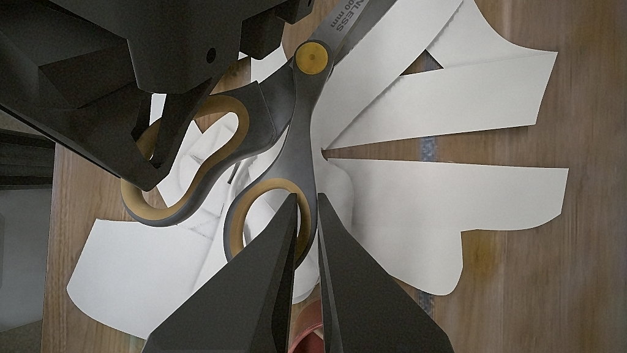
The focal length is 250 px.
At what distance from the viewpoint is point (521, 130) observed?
0.32 metres

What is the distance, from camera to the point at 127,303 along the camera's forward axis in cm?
30.1

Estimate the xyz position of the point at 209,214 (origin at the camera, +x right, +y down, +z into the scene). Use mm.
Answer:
(-127, 46, 311)

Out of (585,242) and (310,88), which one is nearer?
(310,88)

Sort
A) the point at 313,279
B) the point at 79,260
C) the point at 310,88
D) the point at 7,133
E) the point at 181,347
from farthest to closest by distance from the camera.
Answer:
the point at 7,133, the point at 79,260, the point at 313,279, the point at 310,88, the point at 181,347

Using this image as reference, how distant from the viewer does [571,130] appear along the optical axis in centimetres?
32.4

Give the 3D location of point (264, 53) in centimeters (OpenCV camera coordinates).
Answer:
(-1.5, -3.8, 7.9)

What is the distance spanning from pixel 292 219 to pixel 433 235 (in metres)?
0.28

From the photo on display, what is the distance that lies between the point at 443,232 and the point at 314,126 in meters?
0.21

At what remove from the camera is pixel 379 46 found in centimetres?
30.7

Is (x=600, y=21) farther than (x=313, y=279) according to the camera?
Yes

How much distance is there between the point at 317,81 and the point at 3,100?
0.318ft

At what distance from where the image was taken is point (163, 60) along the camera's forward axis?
33mm

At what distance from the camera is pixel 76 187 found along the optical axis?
316 millimetres

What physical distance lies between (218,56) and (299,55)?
8.4 centimetres

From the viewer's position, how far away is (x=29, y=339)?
115.7 cm

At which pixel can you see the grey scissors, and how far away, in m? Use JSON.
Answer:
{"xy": [252, 133], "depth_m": 0.114}

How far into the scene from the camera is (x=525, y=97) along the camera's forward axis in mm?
299
